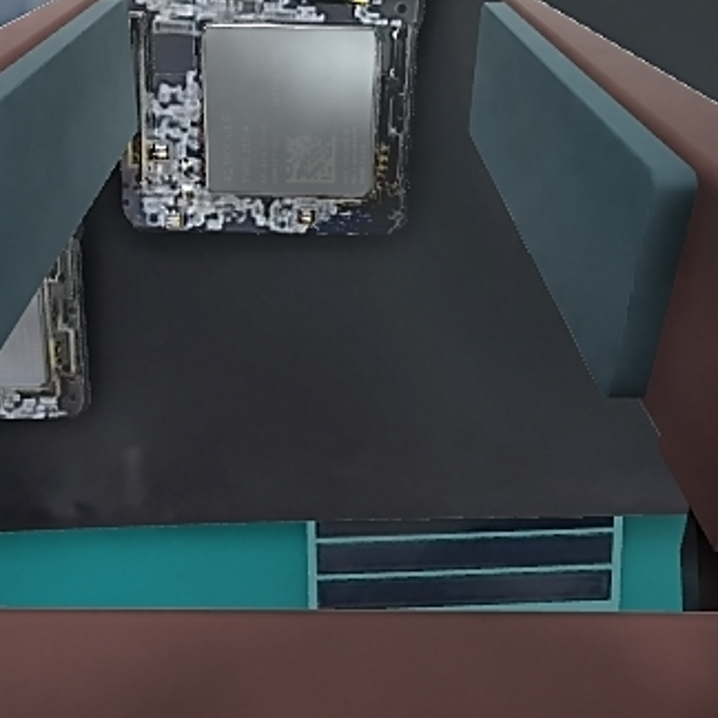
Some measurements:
Q1. How far away from the viewer does the circuit board located at (295, 60) sit?
A1. Around 16.2 cm.

Q2. How far does the camera sit from the point at (182, 446)?
A2. Around 21.8 cm.

Q3. Depth estimate for the point at (495, 309), please.
A3. Around 20.3 cm.

Q4. Could you estimate how far the point at (696, 127) is from the camera?
A4. Around 5.5 cm.

Q5. How far off is the point at (411, 373) from whoever took this picture?
A5. Around 21.1 cm.

Q6. distance from the point at (182, 446) to the circuit board located at (295, 60)?
A6. Around 11.3 cm.

Q7. What's the difference between how far the point at (329, 581) is and how far the point at (231, 236) is from the camera?
A7. Around 5.5 cm.

Q8. How far away from the viewer does the point at (193, 43) sit?
A8. Around 16.0 cm.

